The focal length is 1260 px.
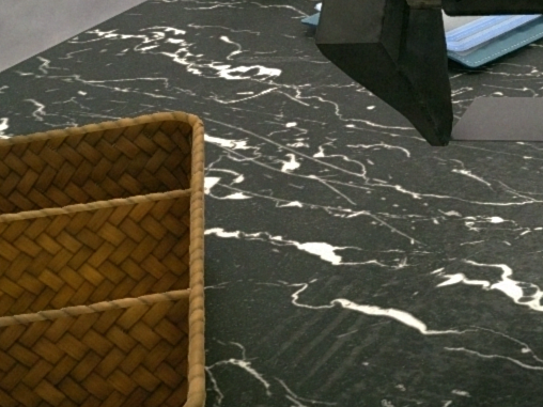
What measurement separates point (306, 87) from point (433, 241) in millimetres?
223

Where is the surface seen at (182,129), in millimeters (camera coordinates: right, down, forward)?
(-42, -35, 597)

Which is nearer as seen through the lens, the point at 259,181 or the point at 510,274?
the point at 510,274

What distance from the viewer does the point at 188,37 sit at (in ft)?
2.956

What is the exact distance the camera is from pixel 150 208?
527mm

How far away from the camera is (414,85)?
40.9 centimetres

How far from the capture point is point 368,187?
0.650 metres

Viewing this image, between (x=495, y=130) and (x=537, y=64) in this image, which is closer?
(x=495, y=130)

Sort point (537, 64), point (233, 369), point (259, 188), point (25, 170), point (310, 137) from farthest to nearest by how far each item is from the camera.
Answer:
point (537, 64) > point (310, 137) > point (259, 188) > point (25, 170) > point (233, 369)

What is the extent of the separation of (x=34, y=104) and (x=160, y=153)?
0.242 m

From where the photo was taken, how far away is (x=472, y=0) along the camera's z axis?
14.06 inches

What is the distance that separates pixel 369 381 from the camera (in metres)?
0.497

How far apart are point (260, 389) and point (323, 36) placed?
169 millimetres

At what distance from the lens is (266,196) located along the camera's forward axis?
657 mm

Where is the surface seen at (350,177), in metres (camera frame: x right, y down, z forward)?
(0.041, -0.013, 0.663)

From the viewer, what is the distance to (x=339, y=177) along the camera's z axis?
2.179 ft

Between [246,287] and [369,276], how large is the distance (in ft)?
0.184

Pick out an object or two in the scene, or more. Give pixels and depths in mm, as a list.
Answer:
- grey credit card (502, 119): 461 mm
